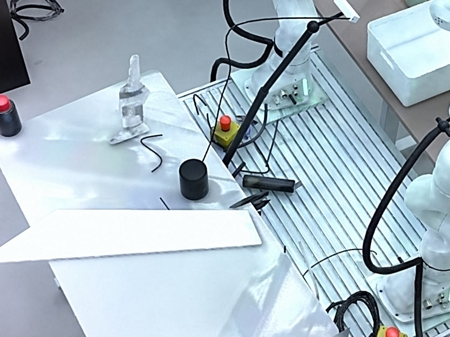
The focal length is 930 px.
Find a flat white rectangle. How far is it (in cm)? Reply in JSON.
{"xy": [87, 240], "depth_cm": 250.3}
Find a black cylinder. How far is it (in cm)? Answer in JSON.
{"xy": [199, 187], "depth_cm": 255.1}
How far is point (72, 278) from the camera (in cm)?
244.0
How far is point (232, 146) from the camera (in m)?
2.693
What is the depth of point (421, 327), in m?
2.398
